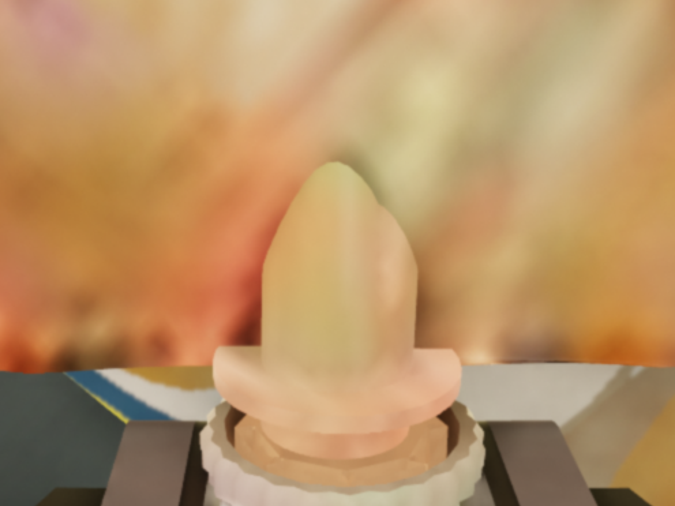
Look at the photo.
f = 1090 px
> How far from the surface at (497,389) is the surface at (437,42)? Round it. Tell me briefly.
Roughly 0.06 m in a straight line.
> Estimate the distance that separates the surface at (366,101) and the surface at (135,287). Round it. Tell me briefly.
~0.02 m
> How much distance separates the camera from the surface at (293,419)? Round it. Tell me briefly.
0.07 m or so.
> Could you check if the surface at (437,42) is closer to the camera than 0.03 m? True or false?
false
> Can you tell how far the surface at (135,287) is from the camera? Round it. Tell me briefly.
0.07 m.
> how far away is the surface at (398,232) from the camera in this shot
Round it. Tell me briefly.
0.07 m, roughly.
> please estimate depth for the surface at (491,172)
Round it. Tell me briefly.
Looks like 0.07 m.
